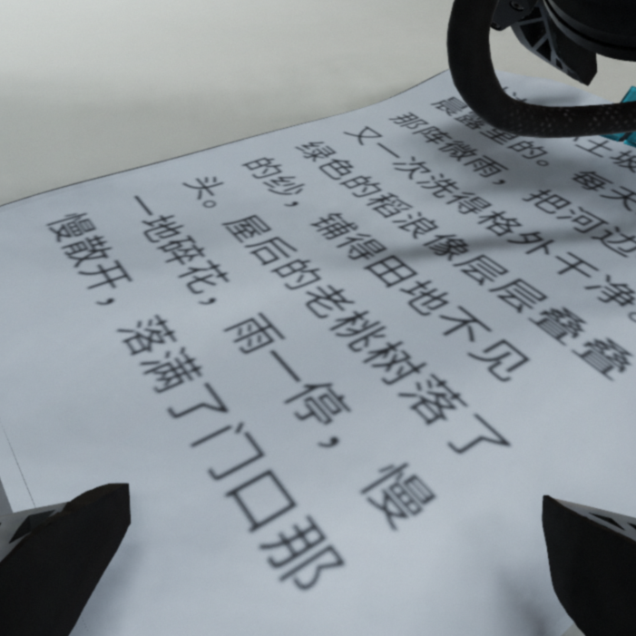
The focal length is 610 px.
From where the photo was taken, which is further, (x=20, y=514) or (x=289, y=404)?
(x=289, y=404)

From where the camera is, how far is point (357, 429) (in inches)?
6.17

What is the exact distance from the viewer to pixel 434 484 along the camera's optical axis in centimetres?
14.5

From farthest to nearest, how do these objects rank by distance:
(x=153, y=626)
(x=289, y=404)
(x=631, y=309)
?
(x=631, y=309)
(x=289, y=404)
(x=153, y=626)

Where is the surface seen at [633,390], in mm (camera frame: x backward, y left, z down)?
(-168, -87, 20)

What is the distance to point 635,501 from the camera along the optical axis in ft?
0.47

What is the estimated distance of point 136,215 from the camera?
226mm

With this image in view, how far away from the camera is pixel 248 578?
127 mm

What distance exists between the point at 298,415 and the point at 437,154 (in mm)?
154

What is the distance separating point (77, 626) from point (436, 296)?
0.432 ft

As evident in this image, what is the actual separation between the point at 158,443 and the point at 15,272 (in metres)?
0.09

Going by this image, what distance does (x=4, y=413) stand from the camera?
15.7 centimetres

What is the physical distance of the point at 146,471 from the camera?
0.15m

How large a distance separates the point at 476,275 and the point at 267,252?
71 mm

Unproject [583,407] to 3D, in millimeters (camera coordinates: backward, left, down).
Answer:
(-163, -71, 24)

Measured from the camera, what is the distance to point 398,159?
0.26 metres

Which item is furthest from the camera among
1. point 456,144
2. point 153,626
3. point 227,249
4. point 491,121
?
point 456,144

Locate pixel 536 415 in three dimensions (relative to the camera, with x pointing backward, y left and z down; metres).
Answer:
(-0.161, -0.057, 0.026)

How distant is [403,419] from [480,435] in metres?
0.02

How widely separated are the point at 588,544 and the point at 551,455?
55 millimetres

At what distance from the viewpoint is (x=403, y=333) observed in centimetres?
18.3

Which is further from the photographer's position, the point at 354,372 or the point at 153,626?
the point at 354,372

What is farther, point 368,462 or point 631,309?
point 631,309
